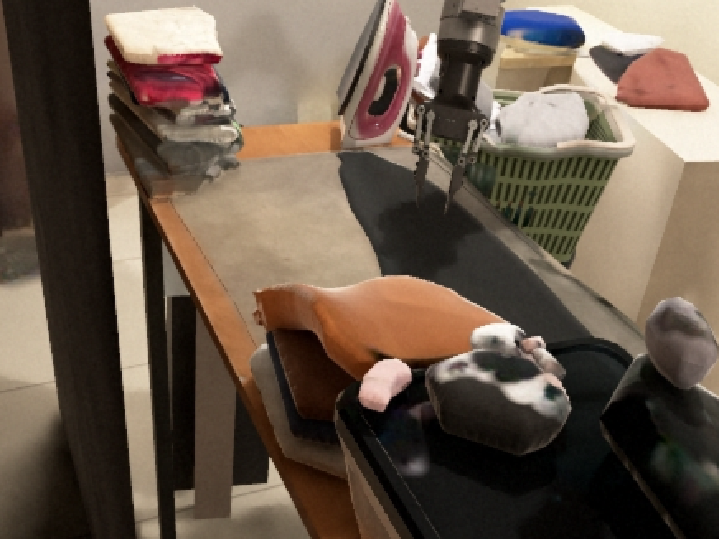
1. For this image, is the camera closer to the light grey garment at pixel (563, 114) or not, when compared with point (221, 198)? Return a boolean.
false
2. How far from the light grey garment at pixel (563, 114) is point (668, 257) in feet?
1.3
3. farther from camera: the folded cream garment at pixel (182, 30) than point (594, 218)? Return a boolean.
false
